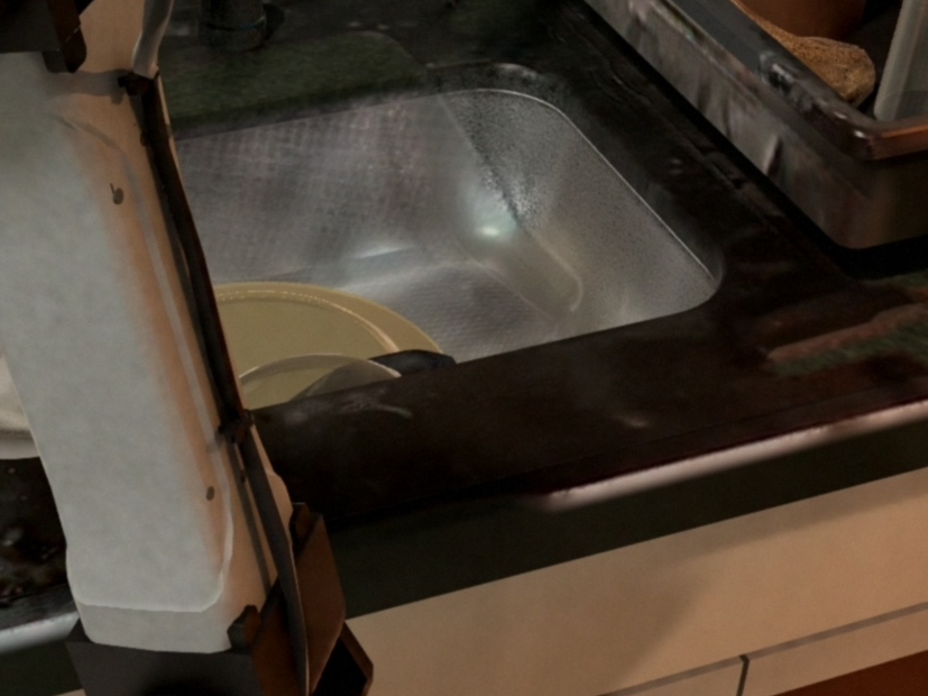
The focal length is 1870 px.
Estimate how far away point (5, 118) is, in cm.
45.3
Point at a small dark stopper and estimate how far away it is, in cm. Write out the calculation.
Pixel: (229, 9)
Edges: (198, 5), (262, 5)
Size in pixels = 262 - 198 = 64 px
Physical size ~ 3.9 cm
Distance = focal length * physical size / size in pixels = 1870 * 3.9 / 64 = 114.0 cm
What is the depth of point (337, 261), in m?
1.17
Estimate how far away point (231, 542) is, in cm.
54.1
